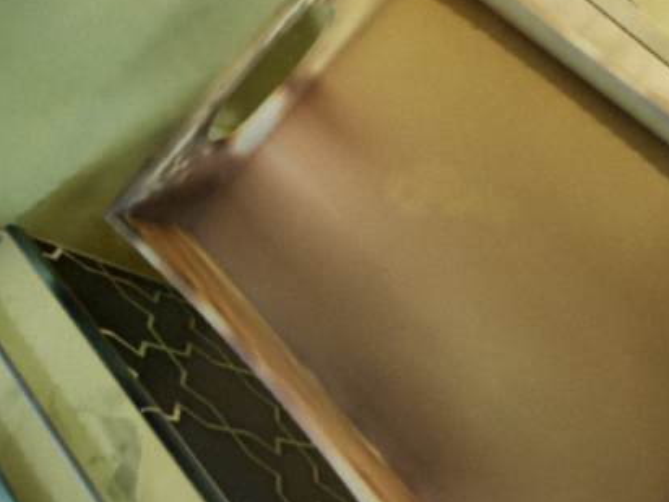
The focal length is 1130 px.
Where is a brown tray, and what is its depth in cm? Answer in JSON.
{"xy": [434, 226], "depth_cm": 86.7}
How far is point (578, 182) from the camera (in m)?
0.84
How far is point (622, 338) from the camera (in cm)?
77.8
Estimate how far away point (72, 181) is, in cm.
103.2
